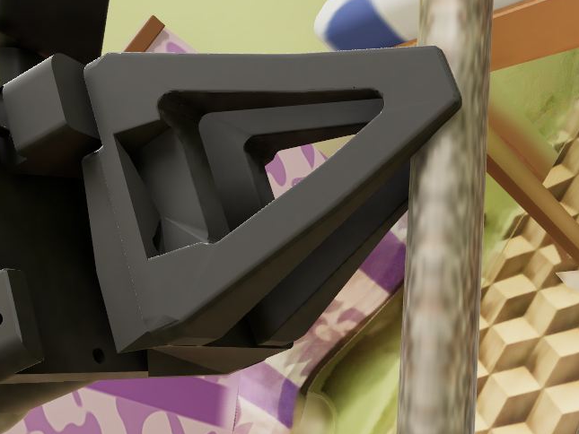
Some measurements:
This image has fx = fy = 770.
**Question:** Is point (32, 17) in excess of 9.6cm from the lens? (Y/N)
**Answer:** Y

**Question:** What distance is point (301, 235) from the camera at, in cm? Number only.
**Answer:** 16.0

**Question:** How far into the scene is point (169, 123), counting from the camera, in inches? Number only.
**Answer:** 6.8

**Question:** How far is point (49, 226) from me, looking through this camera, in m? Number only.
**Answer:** 0.182

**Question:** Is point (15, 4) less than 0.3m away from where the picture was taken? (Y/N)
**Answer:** Y

